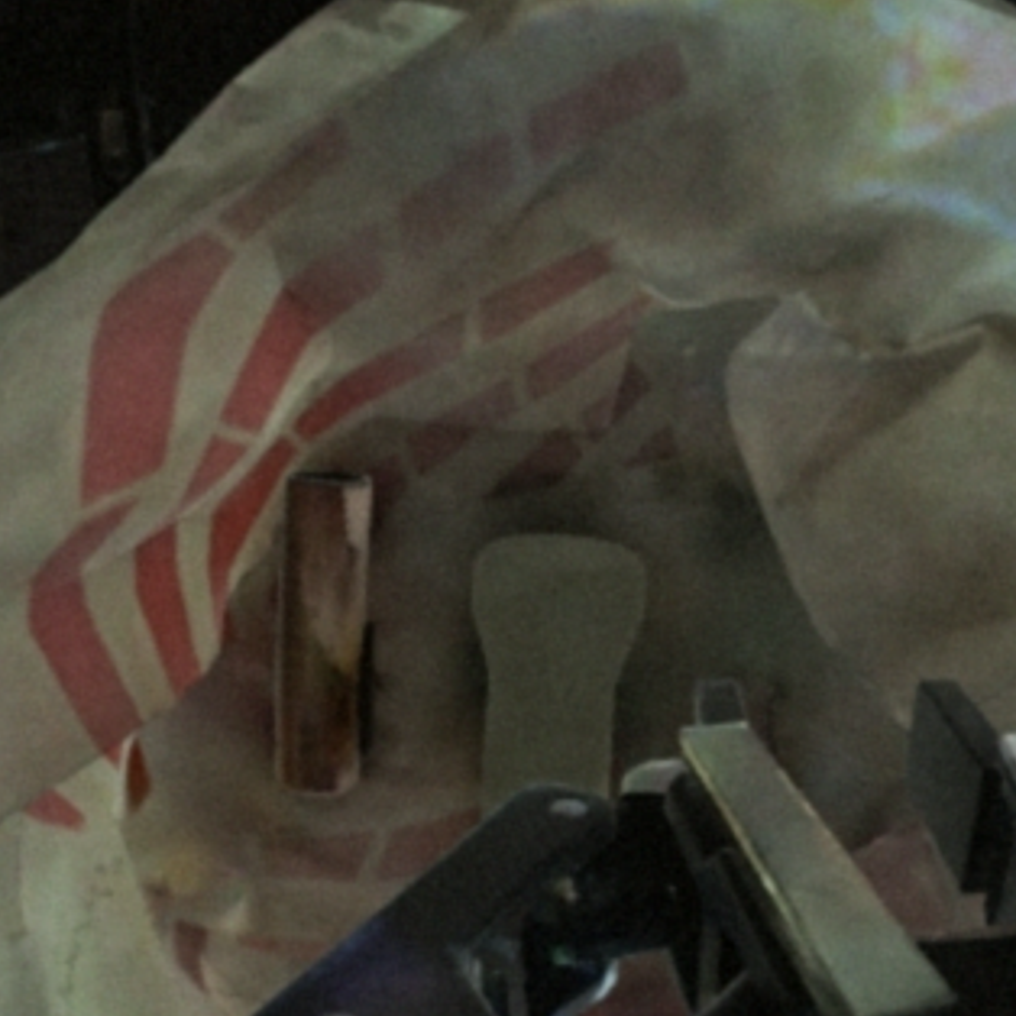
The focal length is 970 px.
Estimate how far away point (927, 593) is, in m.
0.200
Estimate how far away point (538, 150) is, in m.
0.165
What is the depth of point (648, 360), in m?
0.286
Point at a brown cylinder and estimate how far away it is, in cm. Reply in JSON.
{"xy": [315, 658], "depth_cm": 25.6}
